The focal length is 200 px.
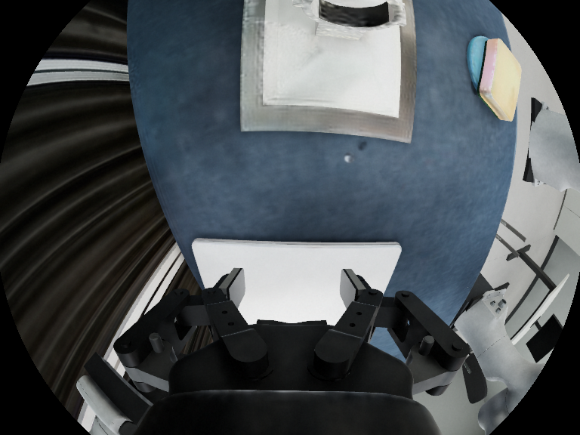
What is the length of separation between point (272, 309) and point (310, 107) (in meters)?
0.297

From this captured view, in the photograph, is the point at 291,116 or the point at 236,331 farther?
the point at 291,116

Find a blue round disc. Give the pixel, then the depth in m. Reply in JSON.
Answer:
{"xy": [472, 76], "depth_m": 0.142}

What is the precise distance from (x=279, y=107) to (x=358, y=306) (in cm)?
18.9

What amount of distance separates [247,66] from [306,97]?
70 millimetres

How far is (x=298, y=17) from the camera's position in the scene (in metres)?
0.128

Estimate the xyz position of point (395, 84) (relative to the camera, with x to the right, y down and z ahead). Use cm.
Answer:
(11.4, -14.4, 16.6)

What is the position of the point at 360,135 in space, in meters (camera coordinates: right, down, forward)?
(0.076, -0.088, 0.198)

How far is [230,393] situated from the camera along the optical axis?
23 mm

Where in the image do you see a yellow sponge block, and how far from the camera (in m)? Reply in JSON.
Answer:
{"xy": [488, 102], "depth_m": 0.142}

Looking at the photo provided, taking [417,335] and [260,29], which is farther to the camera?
[260,29]

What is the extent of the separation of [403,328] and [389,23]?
20.2cm

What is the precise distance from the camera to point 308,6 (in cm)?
8.2

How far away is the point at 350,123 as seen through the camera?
0.192 m

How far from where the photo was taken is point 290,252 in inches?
10.08

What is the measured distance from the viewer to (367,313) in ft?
0.244

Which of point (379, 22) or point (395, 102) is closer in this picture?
point (379, 22)

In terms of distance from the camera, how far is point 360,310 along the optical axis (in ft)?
0.252

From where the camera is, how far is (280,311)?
315 millimetres
